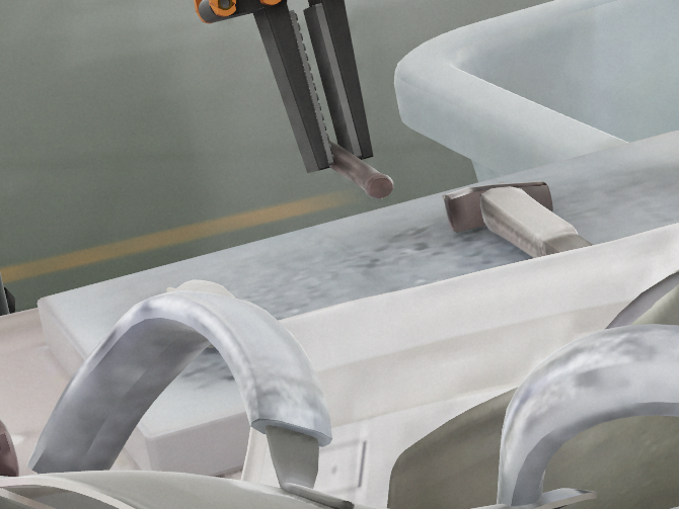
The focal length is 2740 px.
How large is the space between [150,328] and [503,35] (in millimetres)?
1234

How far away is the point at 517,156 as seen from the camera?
1726mm

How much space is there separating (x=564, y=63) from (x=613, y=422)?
1.262 metres

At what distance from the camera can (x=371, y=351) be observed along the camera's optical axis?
847mm

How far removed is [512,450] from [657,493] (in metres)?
0.055

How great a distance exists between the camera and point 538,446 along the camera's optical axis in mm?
680

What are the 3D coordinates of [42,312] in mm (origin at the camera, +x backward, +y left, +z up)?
(-1152, 125, -24)

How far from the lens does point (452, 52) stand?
6.392 ft

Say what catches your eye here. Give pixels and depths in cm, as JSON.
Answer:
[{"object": "thin dark brown rod", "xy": [367, 180], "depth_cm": 103.8}]

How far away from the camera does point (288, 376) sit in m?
0.728

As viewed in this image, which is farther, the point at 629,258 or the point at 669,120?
the point at 669,120

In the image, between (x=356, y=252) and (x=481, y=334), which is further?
(x=356, y=252)

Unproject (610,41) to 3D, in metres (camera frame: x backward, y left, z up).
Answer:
(-2.002, -0.198, 0.155)

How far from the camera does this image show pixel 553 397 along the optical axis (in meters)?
0.674

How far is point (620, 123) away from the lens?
6.610 ft

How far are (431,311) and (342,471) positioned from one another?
2.25 inches

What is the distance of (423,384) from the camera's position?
821mm

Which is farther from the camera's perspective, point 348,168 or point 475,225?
point 475,225
